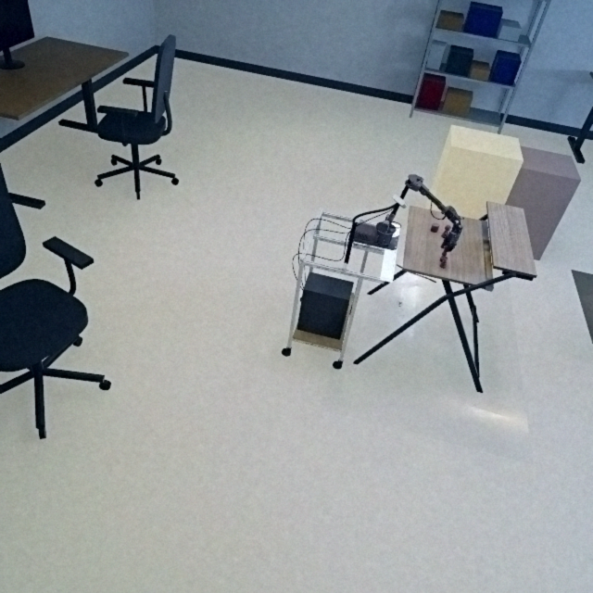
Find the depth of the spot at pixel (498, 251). 2.55m.
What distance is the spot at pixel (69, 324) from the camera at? 2.36m.
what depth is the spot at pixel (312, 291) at 2.75m.
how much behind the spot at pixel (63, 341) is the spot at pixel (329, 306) 0.46m.
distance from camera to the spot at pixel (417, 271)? 2.57m.
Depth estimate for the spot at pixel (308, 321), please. 2.89m.
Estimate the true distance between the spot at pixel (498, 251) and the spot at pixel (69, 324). 2.03m.
